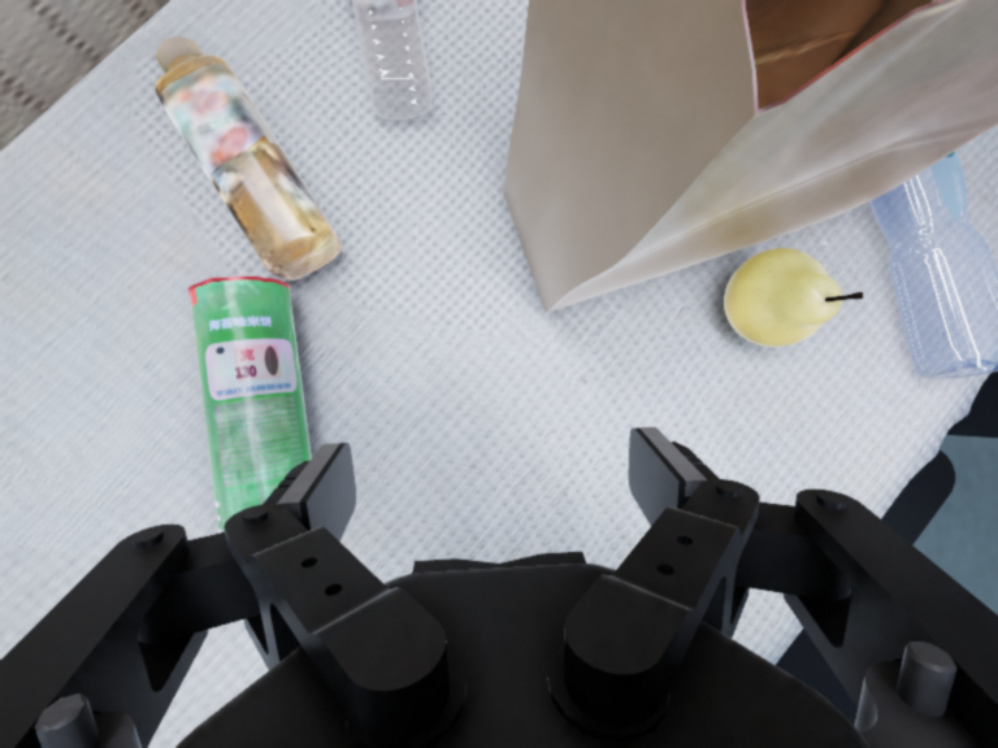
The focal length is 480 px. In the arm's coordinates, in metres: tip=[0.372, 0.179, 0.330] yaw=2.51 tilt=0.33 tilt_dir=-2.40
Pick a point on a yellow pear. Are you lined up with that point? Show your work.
Yellow pear: at (794, 299)
Spot straight below the gripper: (468, 424)
Gap right in the image ≈ 0.227 m
Gap up in the image ≈ 0.079 m
Image right, in the arm's axes = (cos(yaw), sin(yaw)) = (cos(2.51), sin(2.51)) = (-0.807, 0.590)
Image up, in the arm's axes = (-sin(yaw), cos(yaw)) = (-0.590, -0.807)
Move = gap right × image right + gap up × image up = 0.227 × (-0.807, 0.590) + 0.079 × (-0.590, -0.807) = (-0.230, 0.070) m
New position = tip + move = (0.372, 0.179) + (-0.230, 0.070) = (0.142, 0.249) m
Length of the move = √((-0.230)² + 0.070²) = 0.240 m
Lined up (within 0.02 m)? 0.240 ≥ 0.02, so no
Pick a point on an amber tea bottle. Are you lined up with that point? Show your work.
Amber tea bottle: at (205, 109)
Spot straight below the gripper: (468, 424)
Gap right in the image ≈ -0.170 m
Gap up in the image ≈ 0.222 m
Image right, in the arm's axes = (cos(yaw), sin(yaw)) = (cos(2.51), sin(2.51)) = (-0.807, 0.590)
Image up, in the arm's axes = (-sin(yaw), cos(yaw)) = (-0.590, -0.807)
Move = gap right × image right + gap up × image up = -0.170 × (-0.807, 0.590) + 0.222 × (-0.590, -0.807) = (0.006, -0.279) m
New position = tip + move = (0.372, 0.179) + (0.006, -0.279) = (0.378, -0.100) m
Length of the move = √(0.006² + (-0.279)²) = 0.279 m
Lined up (within 0.02 m)? 0.279 ≥ 0.02, so no
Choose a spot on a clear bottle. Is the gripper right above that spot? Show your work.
Clear bottle: at (393, 46)
Spot straight below the gripper: (468, 424)
Gap right in the image ≈ -0.045 m
Gap up in the image ≈ 0.276 m
Image right, in the arm's axes = (cos(yaw), sin(yaw)) = (cos(2.51), sin(2.51)) = (-0.807, 0.590)
Image up, in the arm's axes = (-sin(yaw), cos(yaw)) = (-0.590, -0.807)
Move = gap right × image right + gap up × image up = -0.045 × (-0.807, 0.590) + 0.276 × (-0.590, -0.807) = (-0.127, -0.249) m
New position = tip + move = (0.372, 0.179) + (-0.127, -0.249) = (0.245, -0.070) m
Length of the move = √((-0.127)² + (-0.249)²) = 0.280 m
Lined up (within 0.02 m)? 0.280 ≥ 0.02, so no
